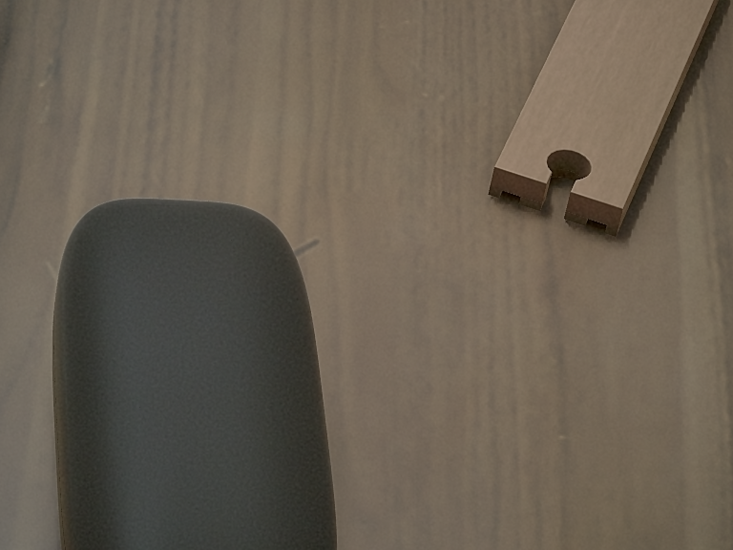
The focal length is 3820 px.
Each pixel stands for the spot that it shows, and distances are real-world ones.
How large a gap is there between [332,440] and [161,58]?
0.16 m

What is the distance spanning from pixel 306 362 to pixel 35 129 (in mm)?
150

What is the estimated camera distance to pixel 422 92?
1.13 metres

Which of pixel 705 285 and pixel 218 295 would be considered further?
pixel 705 285

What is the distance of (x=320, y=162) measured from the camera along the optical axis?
1.10 meters

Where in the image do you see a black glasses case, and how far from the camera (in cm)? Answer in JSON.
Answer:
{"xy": [139, 441], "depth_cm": 94.3}

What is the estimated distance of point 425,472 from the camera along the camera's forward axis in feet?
3.32

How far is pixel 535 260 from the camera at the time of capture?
1081 mm

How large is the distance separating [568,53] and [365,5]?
0.215 ft

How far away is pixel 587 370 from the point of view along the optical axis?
1050 mm

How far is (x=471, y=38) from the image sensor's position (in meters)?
1.15

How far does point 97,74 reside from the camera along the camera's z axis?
43.78 inches

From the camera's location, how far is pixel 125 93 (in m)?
1.11

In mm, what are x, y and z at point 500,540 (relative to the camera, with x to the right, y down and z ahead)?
(35, 69, 997)

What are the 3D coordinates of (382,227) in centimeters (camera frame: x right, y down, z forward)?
(0.4, -1.3, 108.1)

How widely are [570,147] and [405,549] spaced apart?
163 millimetres

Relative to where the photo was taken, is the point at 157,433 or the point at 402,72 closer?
the point at 157,433

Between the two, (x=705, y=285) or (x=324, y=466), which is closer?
(x=324, y=466)
